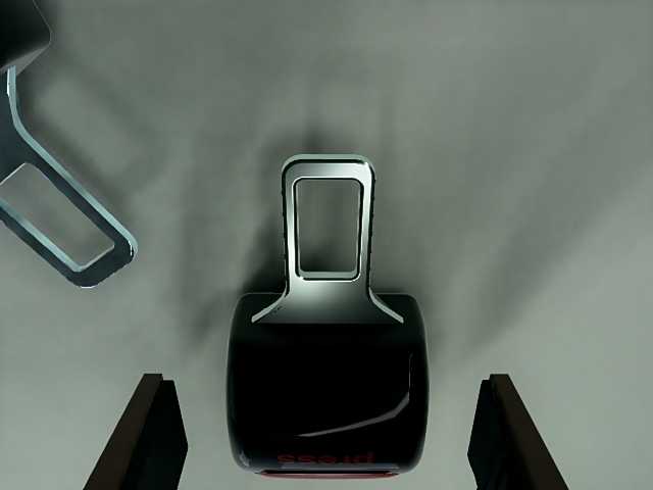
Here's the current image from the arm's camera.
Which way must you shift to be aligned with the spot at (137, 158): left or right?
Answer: left
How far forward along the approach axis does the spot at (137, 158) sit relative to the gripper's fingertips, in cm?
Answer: 2.2
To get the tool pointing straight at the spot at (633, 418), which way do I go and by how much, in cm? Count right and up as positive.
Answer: [9.6, -2.6]
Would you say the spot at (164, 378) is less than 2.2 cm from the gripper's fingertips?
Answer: no
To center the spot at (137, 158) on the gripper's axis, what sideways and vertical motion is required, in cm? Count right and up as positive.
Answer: [-4.3, 5.9]
